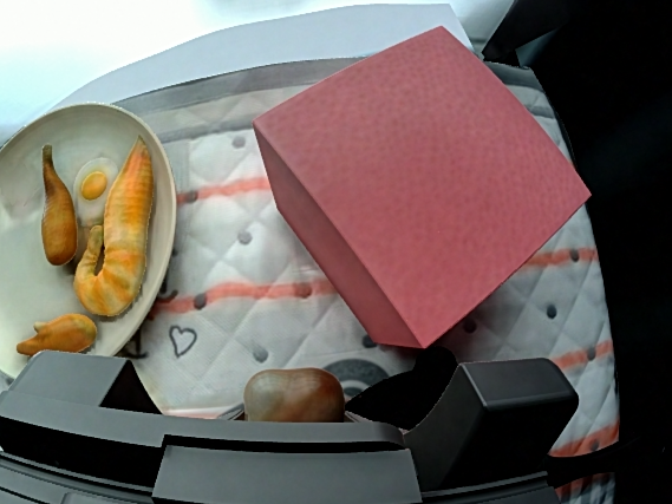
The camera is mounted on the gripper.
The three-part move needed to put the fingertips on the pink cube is 3.6 centimetres right, 11.4 centimetres up and 2.3 centimetres forward.
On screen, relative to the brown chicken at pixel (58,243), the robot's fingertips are lower.
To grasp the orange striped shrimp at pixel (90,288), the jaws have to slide left.
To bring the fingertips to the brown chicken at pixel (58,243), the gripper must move 14.6 centimetres left, 5.4 centimetres up and 7.6 centimetres forward.
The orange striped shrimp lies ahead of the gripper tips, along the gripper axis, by 6.4 centimetres.
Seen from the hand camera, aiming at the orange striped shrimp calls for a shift up.
